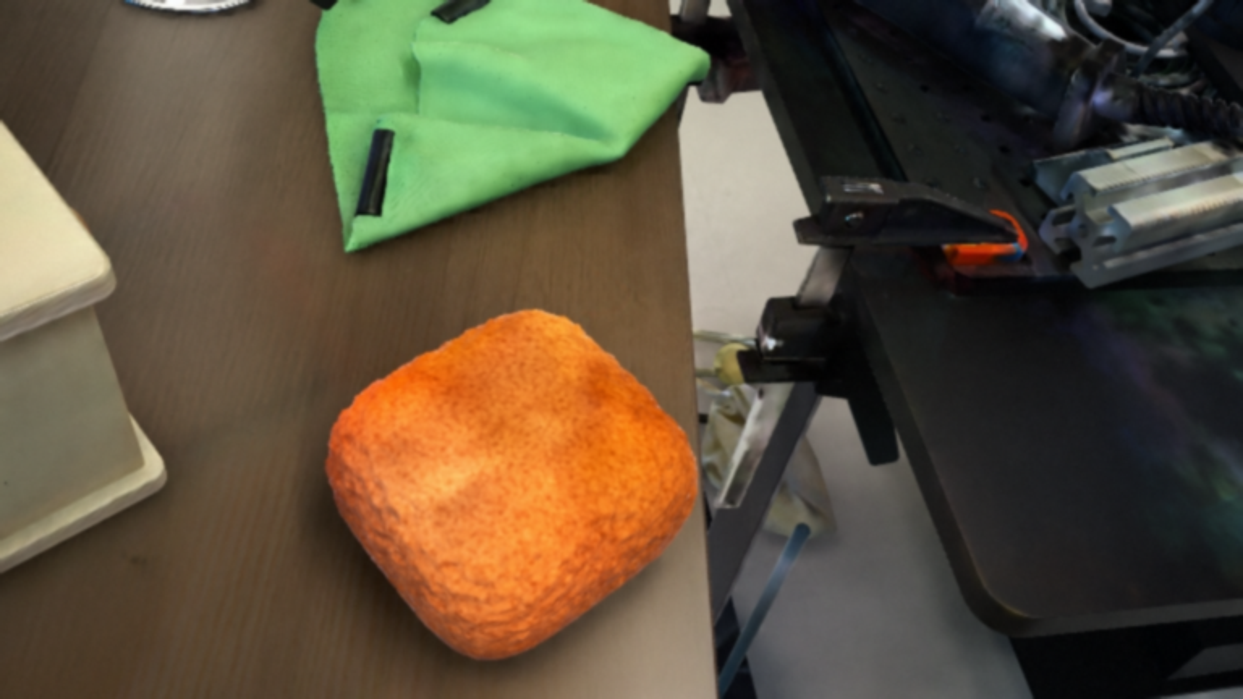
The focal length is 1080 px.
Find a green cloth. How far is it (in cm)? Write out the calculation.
Position in the image: (452, 128)
Edge pixels: (327, 129), (710, 64)
Size in pixels = sqrt((710 - 327)**2 + (129 - 64)**2) = 388 px
True size ~ 19.6 cm
Depth = focal length * true size / size in pixels = 1080 * 19.6 / 388 = 54.6 cm
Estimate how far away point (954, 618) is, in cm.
120.6
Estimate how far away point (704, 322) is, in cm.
143.6
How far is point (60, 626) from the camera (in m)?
0.347
